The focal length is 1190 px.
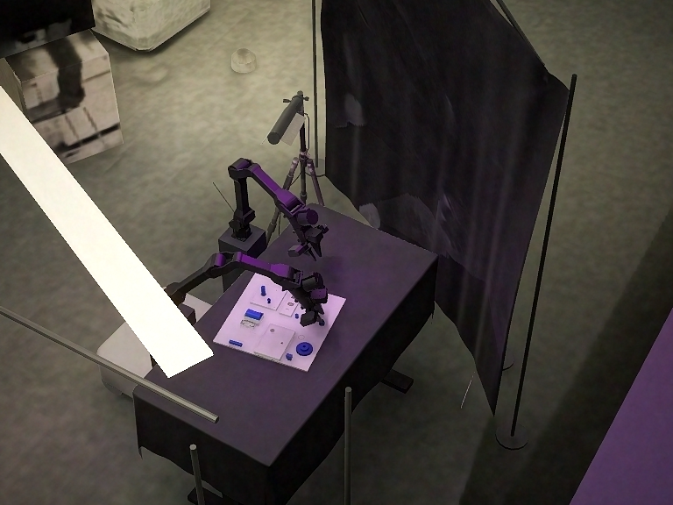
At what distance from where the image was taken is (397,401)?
16.957 feet

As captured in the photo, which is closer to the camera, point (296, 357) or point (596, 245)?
point (296, 357)

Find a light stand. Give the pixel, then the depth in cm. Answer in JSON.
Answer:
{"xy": [286, 128], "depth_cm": 408.3}

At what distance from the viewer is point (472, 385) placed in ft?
17.165

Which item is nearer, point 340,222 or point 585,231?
point 340,222

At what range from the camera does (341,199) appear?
6080mm

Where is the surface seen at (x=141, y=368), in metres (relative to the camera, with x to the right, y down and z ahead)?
(-0.824, 0.490, 5.014)

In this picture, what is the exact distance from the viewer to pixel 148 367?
5017mm

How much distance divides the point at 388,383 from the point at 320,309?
2.907ft

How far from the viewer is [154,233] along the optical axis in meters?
5.907

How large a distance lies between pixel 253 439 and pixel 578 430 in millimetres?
1623

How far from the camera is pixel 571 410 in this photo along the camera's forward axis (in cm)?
513.3

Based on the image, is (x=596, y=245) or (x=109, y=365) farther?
(x=596, y=245)

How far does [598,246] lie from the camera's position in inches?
229.71

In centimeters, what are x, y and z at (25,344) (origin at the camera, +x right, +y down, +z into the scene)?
(-141.4, 41.7, 540.5)

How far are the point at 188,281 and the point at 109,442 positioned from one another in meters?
1.040

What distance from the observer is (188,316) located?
14.871ft

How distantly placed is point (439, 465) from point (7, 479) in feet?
5.859
